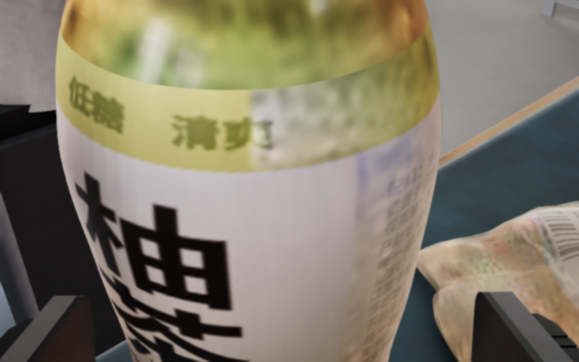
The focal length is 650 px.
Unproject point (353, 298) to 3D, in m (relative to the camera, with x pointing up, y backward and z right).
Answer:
(-0.019, -0.106, 0.010)

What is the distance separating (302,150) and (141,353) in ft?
0.196

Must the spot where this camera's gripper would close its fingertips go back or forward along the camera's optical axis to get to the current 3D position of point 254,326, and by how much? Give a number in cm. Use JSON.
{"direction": "back", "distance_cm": 4.9}

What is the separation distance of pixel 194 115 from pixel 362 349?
5.8cm

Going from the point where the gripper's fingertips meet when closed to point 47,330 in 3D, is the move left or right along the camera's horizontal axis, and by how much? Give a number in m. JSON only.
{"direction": "left", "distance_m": 0.045}

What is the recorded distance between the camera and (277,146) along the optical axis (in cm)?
8.4

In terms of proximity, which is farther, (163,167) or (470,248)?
(470,248)

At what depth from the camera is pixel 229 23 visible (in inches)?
3.14

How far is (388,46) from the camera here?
0.288 ft

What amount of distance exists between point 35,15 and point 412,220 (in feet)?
1.073

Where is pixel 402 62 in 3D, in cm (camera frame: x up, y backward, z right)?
(1.6, -9.0, 1.6)

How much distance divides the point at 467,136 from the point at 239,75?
1.777 metres

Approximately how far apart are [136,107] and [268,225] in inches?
0.93

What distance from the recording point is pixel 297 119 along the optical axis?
0.083 meters

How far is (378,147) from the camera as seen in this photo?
0.090 metres

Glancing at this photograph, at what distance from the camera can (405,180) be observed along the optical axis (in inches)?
3.80

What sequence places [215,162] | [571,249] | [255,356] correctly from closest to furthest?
[215,162] < [255,356] < [571,249]

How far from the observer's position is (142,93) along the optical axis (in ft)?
0.275

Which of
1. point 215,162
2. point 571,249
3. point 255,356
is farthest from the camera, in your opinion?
point 571,249

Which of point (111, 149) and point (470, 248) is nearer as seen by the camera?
point (111, 149)

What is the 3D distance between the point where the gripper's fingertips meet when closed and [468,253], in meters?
0.124

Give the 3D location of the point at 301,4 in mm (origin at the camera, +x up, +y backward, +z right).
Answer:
(22, -81, 1)

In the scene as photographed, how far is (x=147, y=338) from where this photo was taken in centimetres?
11.4

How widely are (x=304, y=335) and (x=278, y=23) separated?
0.169ft

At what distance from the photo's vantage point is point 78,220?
438mm

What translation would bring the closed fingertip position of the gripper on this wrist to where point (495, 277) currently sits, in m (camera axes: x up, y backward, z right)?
(-0.004, -0.095, 0.080)
